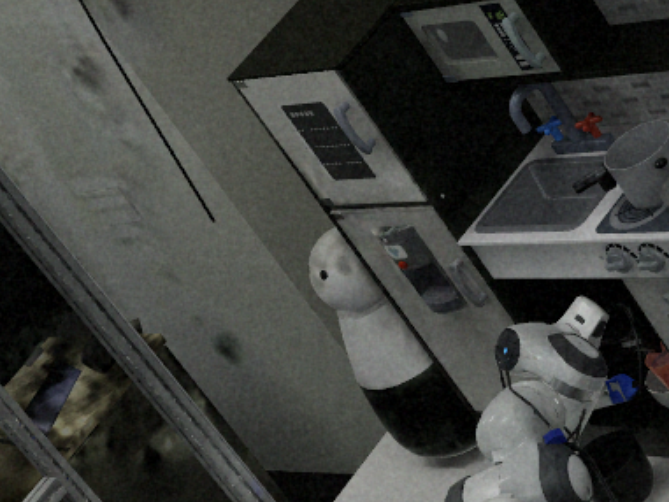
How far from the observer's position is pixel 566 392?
3691 mm

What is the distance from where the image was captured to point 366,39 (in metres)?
3.773

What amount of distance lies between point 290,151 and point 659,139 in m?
0.690

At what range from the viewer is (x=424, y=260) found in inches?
157.05

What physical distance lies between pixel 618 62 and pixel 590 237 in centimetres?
27.7

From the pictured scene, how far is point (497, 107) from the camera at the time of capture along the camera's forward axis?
3.946 m

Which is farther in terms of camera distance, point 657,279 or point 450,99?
point 450,99

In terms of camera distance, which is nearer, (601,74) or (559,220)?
(601,74)

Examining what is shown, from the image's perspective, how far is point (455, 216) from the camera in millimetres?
3886

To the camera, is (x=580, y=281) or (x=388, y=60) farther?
(x=580, y=281)

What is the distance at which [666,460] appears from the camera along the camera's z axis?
13.152 feet

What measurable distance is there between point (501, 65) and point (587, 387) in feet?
1.733

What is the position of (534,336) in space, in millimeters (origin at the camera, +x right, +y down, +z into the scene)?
(317, 135, 3731)

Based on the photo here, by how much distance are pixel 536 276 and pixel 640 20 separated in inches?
18.56

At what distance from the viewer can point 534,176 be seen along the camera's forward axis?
394.3cm

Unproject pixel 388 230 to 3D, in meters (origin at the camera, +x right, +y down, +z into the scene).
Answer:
(0.092, -0.034, 3.986)

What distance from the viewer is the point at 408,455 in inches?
177.46
